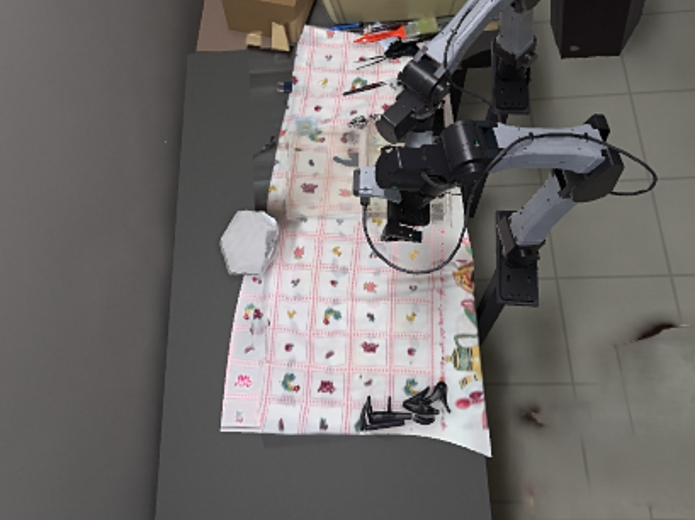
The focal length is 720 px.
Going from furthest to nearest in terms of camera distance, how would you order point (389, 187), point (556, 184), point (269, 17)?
point (269, 17) > point (556, 184) > point (389, 187)

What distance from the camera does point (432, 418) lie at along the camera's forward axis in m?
1.455

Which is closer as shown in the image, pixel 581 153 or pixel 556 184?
pixel 581 153

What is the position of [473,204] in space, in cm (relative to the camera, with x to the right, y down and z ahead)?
(39.1, -17.8, 236.9)

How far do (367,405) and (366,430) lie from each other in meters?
0.049

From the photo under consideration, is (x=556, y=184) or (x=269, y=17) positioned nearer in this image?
(x=556, y=184)

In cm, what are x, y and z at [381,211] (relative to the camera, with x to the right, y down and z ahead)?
(7.0, -10.5, 157.8)

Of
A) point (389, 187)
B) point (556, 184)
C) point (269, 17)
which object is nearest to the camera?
point (389, 187)

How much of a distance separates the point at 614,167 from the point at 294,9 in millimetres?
877

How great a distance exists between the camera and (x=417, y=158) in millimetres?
1094

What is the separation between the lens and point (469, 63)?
1976 millimetres

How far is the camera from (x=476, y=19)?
1315mm

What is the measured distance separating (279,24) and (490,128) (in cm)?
84.7

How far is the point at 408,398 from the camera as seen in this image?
4.820ft

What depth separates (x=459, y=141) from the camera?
42.27 inches

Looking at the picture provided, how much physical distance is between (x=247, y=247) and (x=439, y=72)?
549 mm

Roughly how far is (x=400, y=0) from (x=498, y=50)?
0.344 m

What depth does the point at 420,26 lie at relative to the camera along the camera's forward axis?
1796mm

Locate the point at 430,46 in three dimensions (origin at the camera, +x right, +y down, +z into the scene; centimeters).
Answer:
(14.9, -38.8, 133.3)

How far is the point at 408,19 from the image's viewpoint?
1813mm

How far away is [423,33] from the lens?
5.877 ft

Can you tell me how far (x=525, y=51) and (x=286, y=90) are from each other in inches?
21.42

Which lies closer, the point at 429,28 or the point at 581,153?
the point at 581,153
